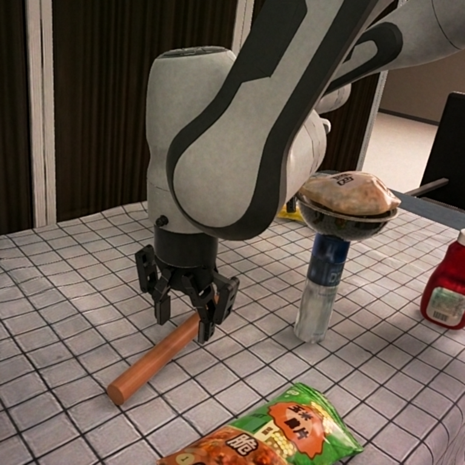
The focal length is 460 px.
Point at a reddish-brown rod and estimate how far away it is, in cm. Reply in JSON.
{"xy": [134, 373], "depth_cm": 51.1}
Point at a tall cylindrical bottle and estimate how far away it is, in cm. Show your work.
Location: (313, 315)
Edge pixels: (301, 295), (334, 303)
Apparent size = sqrt((334 - 301)**2 + (303 - 295)**2) = 34 px
Real size ~ 4.6 cm
Depth = focal length * real size / apparent size = 460 * 4.6 / 34 = 62.2 cm
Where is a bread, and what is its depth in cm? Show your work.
Location: (350, 194)
Edge pixels: (301, 193), (391, 193)
Apparent size = 391 - 301 = 90 px
Real size ~ 11.1 cm
Depth = focal length * real size / apparent size = 460 * 11.1 / 90 = 56.7 cm
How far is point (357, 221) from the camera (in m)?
0.529
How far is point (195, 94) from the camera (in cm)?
41.0
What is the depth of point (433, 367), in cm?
63.1
